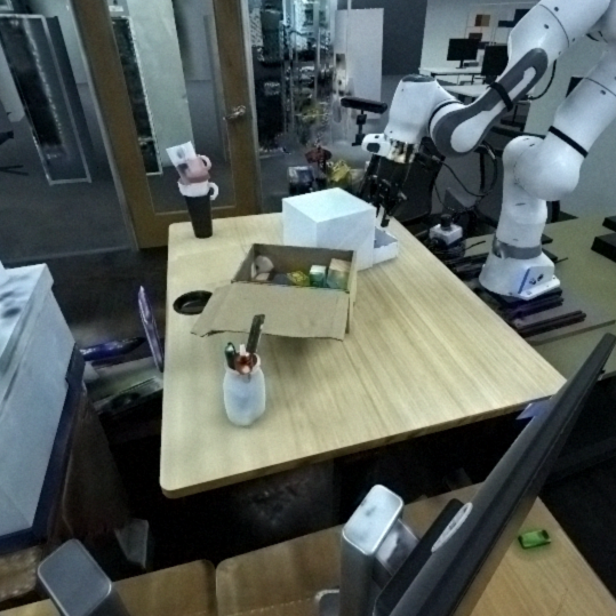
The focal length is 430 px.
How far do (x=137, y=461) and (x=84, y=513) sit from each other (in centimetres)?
35.3

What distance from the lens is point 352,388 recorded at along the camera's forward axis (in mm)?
742

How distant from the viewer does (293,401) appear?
72.0cm

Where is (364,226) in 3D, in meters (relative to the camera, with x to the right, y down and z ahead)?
(0.133, -0.191, 0.996)

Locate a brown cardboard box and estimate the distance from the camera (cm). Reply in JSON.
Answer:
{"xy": [320, 310], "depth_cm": 75.5}

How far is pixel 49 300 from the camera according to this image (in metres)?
1.022

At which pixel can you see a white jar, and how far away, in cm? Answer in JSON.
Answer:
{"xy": [240, 402], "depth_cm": 65.1}

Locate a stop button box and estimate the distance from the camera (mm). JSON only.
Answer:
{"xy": [439, 234], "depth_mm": 1374}

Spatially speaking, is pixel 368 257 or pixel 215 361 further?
pixel 368 257

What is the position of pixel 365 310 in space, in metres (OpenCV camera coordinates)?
(0.126, 0.004, 0.929)

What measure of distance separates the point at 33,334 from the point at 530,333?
112.7 cm

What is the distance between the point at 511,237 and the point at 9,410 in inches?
44.65

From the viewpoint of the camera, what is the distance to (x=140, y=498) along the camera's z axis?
147.0 centimetres

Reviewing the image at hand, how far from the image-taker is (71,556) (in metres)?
0.371

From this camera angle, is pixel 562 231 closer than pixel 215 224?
No

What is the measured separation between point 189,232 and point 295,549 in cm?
87.5

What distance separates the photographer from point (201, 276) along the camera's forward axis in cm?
105.7

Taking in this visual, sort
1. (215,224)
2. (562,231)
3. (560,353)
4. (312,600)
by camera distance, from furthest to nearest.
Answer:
(562,231) > (215,224) > (560,353) > (312,600)

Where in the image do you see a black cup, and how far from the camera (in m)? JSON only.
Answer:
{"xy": [199, 225], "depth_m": 1.198}

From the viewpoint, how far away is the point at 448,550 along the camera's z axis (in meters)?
0.278

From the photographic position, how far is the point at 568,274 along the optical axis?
1.311 metres
